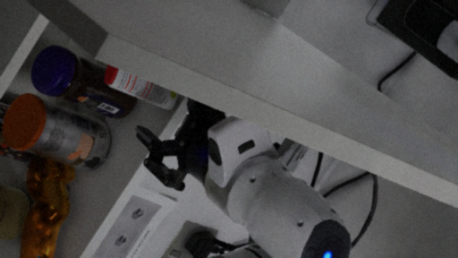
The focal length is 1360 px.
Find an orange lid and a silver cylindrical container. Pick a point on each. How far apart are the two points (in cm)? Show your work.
Orange lid: pixel (16, 118), depth ≈ 178.7 cm
Silver cylindrical container: pixel (77, 138), depth ≈ 180.3 cm
Gap across the image ≈ 8.2 cm
Depth gap = 180.3 - 178.7 = 1.6 cm
Distance = √(gap across the image² + depth gap²) = √(8.2² + 1.6²) = 8.4 cm
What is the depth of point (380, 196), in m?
2.38
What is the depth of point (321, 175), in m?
2.46
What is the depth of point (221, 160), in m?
1.51
